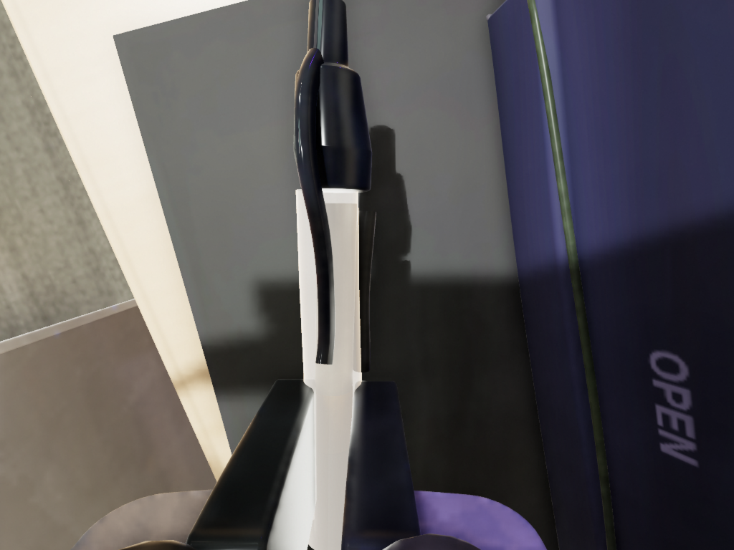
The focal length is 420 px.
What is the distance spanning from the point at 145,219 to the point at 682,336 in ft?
0.419

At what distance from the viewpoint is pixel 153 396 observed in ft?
0.973

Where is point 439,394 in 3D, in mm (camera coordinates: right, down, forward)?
(18, 30, 105)

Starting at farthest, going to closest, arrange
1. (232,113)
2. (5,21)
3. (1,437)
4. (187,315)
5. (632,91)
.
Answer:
(5,21) → (1,437) → (187,315) → (232,113) → (632,91)

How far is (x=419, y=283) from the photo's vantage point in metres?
0.101

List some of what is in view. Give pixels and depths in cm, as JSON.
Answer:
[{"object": "pen", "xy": [325, 266], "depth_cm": 5.9}]

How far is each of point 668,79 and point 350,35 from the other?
6.3 cm

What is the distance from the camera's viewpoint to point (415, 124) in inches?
3.79

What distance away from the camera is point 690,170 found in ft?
0.204

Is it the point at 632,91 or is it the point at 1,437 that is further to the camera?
the point at 1,437

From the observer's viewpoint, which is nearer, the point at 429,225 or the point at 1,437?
the point at 429,225

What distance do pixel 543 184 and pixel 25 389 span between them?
0.823ft

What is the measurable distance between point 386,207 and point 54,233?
1031mm

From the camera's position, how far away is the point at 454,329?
0.103 metres

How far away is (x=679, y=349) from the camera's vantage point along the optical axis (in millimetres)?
69

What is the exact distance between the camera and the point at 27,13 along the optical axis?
11.2 centimetres

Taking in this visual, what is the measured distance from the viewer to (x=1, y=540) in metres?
0.173

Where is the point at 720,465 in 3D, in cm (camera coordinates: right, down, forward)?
(5.7, 3.1, 6.8)
